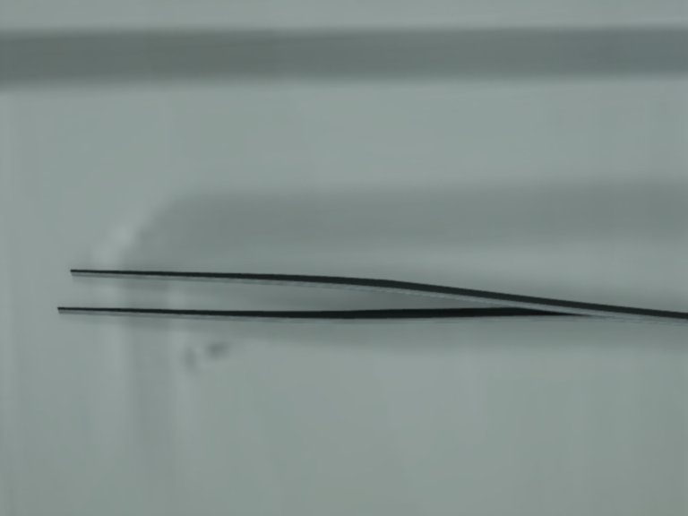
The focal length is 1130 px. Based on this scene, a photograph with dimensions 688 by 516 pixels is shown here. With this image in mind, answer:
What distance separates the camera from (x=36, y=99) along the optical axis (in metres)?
0.244

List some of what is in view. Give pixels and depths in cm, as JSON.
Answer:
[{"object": "long thin strips", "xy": [590, 313], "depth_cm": 25.2}]

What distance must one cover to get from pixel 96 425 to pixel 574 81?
13.5 cm

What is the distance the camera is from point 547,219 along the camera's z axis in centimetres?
26.0

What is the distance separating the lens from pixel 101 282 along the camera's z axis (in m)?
0.239

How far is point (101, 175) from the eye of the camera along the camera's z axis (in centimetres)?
24.4

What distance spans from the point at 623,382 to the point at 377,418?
0.189 ft

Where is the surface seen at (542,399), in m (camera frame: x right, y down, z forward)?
(0.044, 0.032, 0.251)

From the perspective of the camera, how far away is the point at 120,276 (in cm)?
23.8

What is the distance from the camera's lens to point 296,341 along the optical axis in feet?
0.800

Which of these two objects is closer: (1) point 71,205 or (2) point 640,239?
(1) point 71,205

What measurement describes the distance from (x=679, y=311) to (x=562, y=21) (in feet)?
0.244

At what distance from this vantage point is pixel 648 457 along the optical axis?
0.253m

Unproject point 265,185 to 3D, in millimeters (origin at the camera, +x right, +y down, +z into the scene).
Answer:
(-17, -16, 250)

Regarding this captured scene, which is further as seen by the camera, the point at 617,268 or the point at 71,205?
the point at 617,268

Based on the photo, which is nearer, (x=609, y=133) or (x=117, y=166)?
(x=117, y=166)

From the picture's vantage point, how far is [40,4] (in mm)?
249

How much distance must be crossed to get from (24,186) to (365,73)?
80mm
